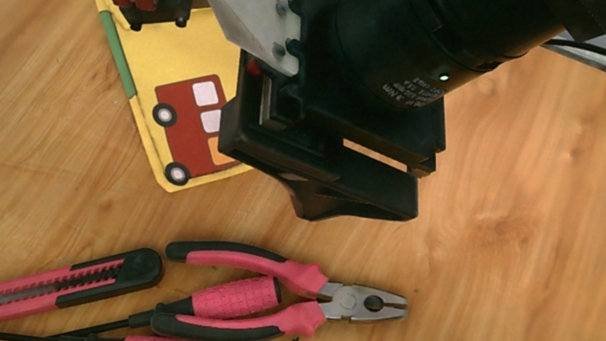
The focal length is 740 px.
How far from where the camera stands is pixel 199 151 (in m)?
0.521

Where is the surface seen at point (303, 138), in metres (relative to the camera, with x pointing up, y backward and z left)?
(0.013, -0.292, 0.000)

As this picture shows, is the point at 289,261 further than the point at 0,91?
No

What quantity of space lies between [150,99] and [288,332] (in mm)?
200

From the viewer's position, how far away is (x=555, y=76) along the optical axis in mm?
557

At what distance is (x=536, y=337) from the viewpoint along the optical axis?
1.547 feet

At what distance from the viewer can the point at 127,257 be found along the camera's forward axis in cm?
48.3

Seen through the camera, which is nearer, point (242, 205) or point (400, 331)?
point (400, 331)

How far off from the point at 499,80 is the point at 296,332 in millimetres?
247

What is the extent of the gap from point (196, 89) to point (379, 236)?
171 mm

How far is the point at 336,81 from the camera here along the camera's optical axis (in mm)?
288

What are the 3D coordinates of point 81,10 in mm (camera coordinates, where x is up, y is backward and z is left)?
(124, -584, 172)

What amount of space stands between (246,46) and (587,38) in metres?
0.120

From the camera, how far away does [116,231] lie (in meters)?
0.505

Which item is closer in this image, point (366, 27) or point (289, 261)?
point (366, 27)

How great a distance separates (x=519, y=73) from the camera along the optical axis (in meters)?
0.558

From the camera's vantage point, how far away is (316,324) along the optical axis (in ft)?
1.514

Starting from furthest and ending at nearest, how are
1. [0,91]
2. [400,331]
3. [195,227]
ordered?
[0,91] → [195,227] → [400,331]

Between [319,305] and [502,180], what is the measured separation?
162 millimetres

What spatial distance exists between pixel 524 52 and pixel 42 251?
0.360 meters

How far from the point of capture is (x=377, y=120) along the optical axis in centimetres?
29.6

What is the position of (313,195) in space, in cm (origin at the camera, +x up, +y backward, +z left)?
(-1.2, -36.3, -0.5)

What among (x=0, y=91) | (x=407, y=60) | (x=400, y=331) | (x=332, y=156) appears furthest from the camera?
(x=0, y=91)
